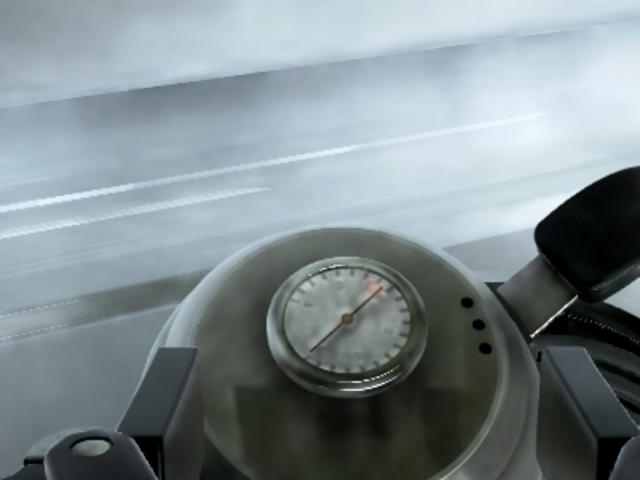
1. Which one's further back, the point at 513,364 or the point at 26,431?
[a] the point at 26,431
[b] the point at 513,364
[a] the point at 26,431
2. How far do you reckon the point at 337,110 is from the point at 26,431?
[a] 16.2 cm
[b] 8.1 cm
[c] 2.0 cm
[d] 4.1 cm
[a] 16.2 cm
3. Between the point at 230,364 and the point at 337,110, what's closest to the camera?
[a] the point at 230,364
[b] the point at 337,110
[a] the point at 230,364
